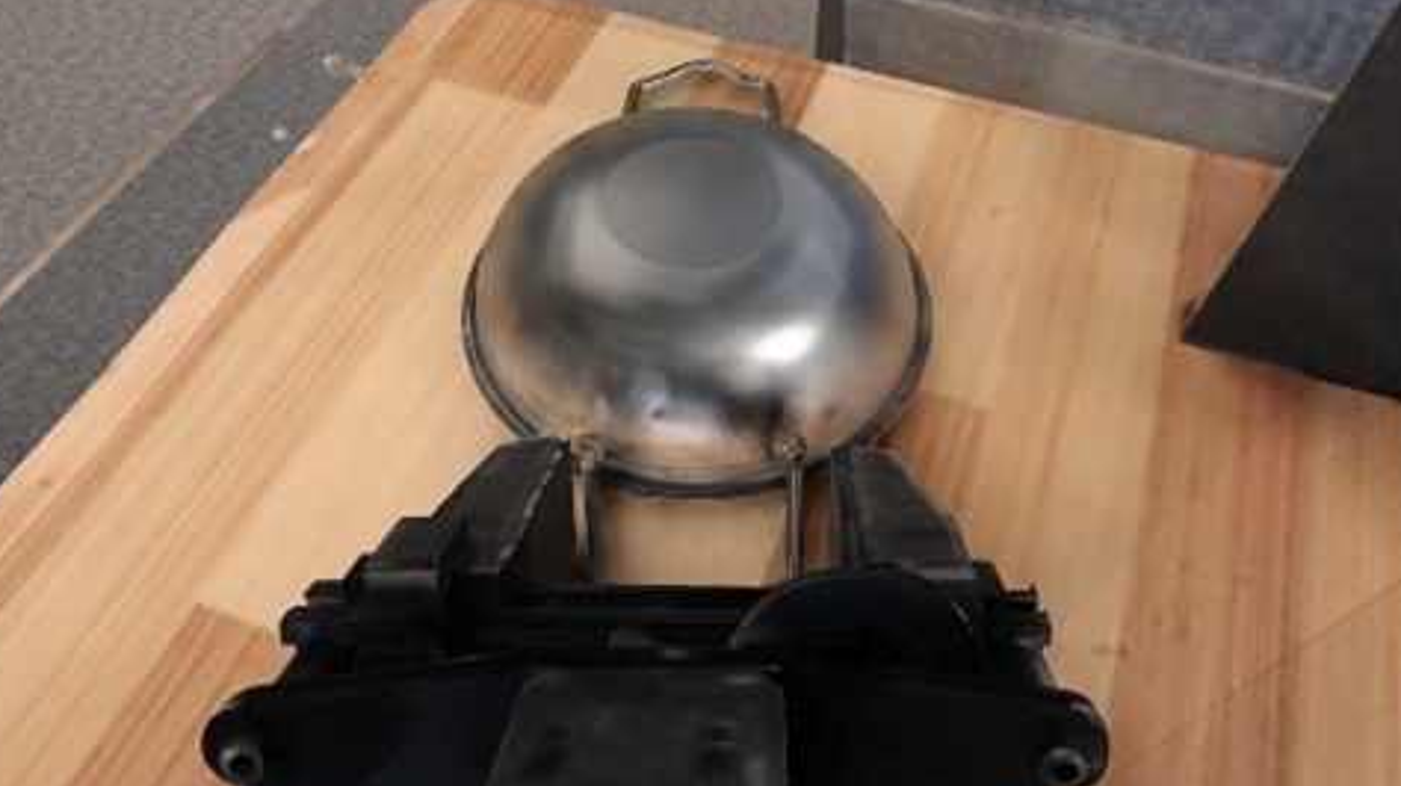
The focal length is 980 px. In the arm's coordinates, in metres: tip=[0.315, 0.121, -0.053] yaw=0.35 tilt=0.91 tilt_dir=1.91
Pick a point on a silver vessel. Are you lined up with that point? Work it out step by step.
Silver vessel: pixel (672, 299)
Going straight down, the gripper lands at: (697, 516)
Gap right in the picture ≈ -0.004 m
Gap up in the picture ≈ 0.028 m
Picture right, in the arm's axes = (cos(yaw), sin(yaw)) = (cos(0.35), sin(0.35)) = (0.939, 0.343)
Picture up, in the arm's axes = (-sin(yaw), cos(yaw)) = (-0.343, 0.939)
Move = gap right × picture right + gap up × picture up = -0.004 × (0.939, 0.343) + 0.028 × (-0.343, 0.939) = (-0.013, 0.025) m
Goal = tip + move = (0.315, 0.121) + (-0.013, 0.025) = (0.302, 0.146) m
Length of the move = √((-0.013)² + 0.025²) = 0.028 m
Lined up (within 0.02 m)? 0.028 ≥ 0.02, so no
